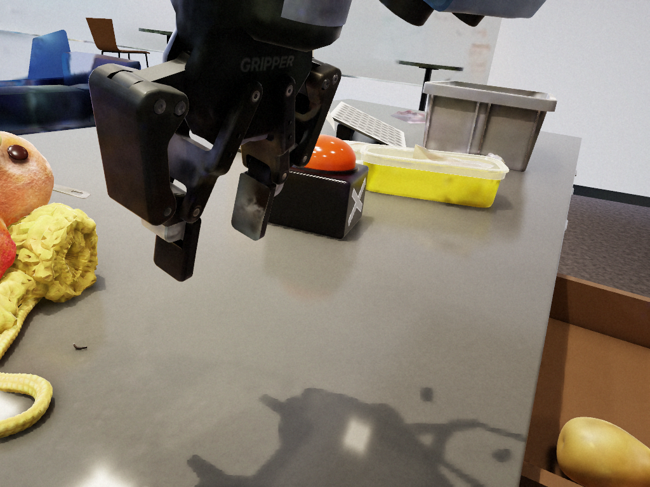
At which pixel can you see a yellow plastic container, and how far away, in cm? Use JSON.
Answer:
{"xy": [477, 191], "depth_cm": 78.5}

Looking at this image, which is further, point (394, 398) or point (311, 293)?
point (311, 293)

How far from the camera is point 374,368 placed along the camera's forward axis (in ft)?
1.217

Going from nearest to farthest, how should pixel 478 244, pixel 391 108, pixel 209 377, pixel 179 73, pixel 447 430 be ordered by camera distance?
1. pixel 179 73
2. pixel 447 430
3. pixel 209 377
4. pixel 478 244
5. pixel 391 108

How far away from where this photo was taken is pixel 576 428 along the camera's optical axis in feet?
1.467

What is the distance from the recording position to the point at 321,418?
31.5cm

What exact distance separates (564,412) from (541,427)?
4.7cm

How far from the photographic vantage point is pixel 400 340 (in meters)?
0.409

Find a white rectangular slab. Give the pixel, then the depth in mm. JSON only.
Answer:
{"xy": [371, 126], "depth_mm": 1229}

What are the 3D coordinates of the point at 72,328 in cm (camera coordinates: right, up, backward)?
(-19.7, -6.6, -37.7)

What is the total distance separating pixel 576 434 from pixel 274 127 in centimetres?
40.2

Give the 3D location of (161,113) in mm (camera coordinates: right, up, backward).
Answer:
(-57, 45, -168)

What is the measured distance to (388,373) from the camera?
36.7cm

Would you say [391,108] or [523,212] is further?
[391,108]

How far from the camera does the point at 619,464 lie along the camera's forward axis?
42.0 centimetres

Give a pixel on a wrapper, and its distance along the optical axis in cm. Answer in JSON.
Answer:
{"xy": [404, 116], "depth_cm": 174.3}

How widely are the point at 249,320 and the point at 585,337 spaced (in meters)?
0.534

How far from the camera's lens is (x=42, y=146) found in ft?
2.804

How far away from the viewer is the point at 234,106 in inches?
7.89

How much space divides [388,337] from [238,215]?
191mm
